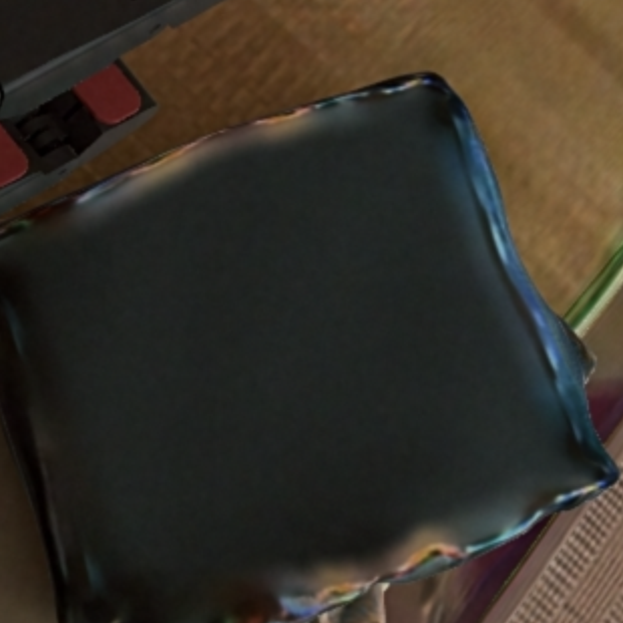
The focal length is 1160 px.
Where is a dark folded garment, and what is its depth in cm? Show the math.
Position in the image: (260, 475)
Opposite edges: (16, 469), (530, 276)
Apparent size = √((530 - 16)² + (469 - 276)²) = 549 px
True size ≈ 28.9 cm
Depth = focal length × true size / apparent size = 1160 × 28.9 / 549 = 61.1 cm
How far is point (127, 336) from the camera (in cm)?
59.2
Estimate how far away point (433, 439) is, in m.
0.627
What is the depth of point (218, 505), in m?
0.593
